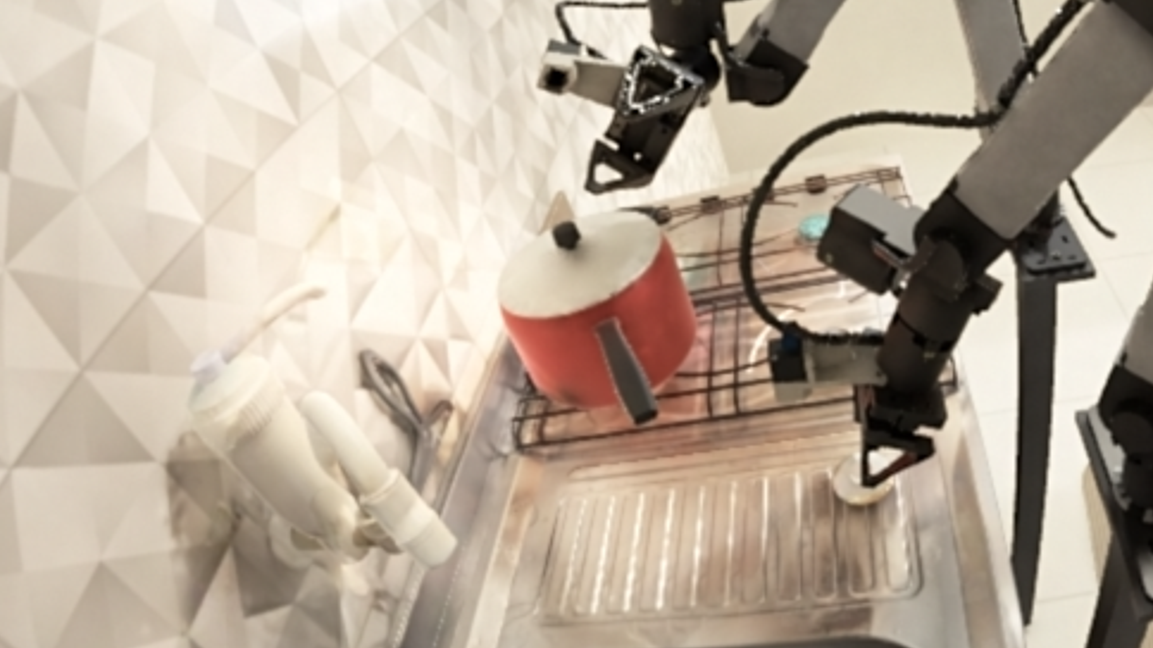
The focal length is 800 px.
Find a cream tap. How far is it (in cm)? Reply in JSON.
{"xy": [327, 501], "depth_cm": 51.7}
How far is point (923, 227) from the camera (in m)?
0.51
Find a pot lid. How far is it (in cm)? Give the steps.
Pixel: (589, 253)
Edge pixels: (495, 290), (660, 235)
Size in the image = √((660 − 495)² + (290 − 235)²) = 174 px
Real size ≈ 18.3 cm
Distance from the camera = focal length × real size / size in the image = 800 × 18.3 / 174 = 84.1 cm
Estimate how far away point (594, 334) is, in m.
0.76
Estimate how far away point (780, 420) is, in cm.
81.8
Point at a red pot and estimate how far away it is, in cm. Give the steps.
Pixel: (656, 346)
Edge pixels: (533, 378), (695, 309)
Size in the image = √((695 − 533)² + (378 − 309)²) = 176 px
Real size ≈ 18.7 cm
Distance from the camera = focal length × real size / size in the image = 800 × 18.7 / 176 = 85.0 cm
